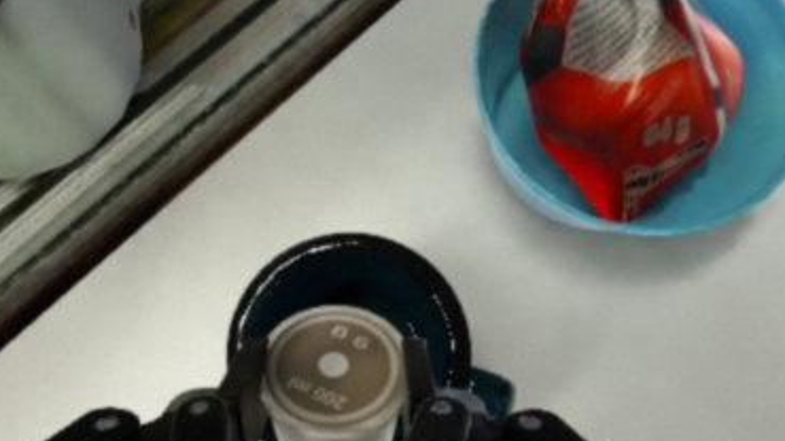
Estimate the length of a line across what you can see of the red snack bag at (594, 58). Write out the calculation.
Physical size ≈ 10.2 cm
Edge pixels: (526, 90), (703, 9)
Apparent size = √((703 − 526)² + (90 − 9)²) = 195 px
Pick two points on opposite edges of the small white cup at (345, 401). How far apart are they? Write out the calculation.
Physical size ≈ 3.9 cm
Edge pixels: (260, 401), (403, 401)
Apparent size = 403 − 260 = 143 px
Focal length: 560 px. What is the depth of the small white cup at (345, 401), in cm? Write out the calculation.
Distance from the camera = focal length × physical size / apparent size = 560 × 3.9 / 143 = 15.3 cm
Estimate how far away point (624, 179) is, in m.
0.299
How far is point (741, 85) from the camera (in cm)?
30.1
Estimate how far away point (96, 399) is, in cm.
32.5
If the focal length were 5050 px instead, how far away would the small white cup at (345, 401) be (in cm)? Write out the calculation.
Distance from the camera = focal length × physical size / apparent size = 5050 × 3.9 / 143 = 137.7 cm
